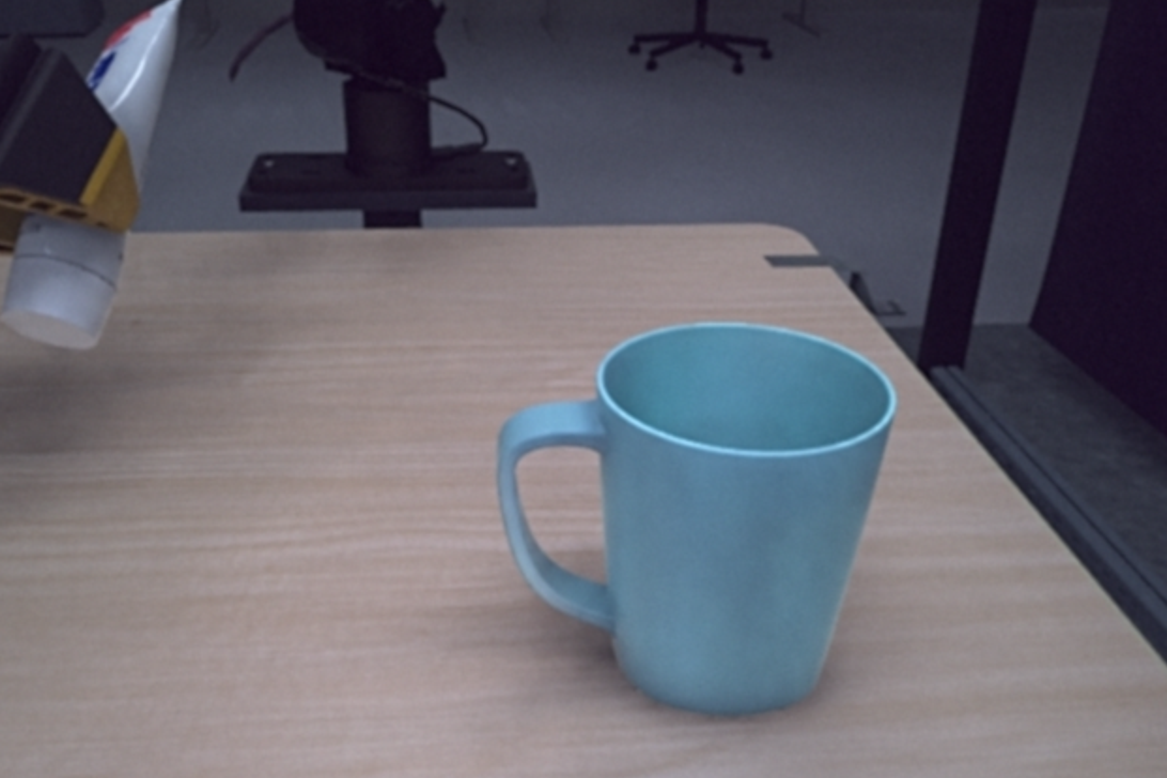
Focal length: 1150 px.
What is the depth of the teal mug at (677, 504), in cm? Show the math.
Actual size ≈ 11.0 cm
Edges: (496, 456), (856, 552)
Size in pixels = √((856 − 496)² + (552 − 456)²) = 373 px
Depth = focal length × actual size ÷ size in pixels = 1150 × 11.0 ÷ 373 = 33.9 cm
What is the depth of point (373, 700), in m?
0.370
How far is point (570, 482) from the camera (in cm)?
48.8
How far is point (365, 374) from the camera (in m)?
0.576
